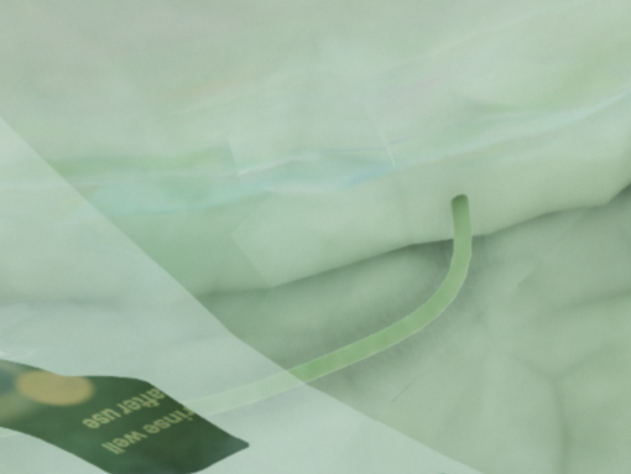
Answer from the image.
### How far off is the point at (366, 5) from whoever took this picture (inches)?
~5.0 in

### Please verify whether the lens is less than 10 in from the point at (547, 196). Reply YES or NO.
YES

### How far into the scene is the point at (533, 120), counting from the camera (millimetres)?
~182 mm

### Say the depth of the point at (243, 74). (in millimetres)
~138 mm

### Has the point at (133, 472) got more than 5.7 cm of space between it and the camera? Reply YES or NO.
YES

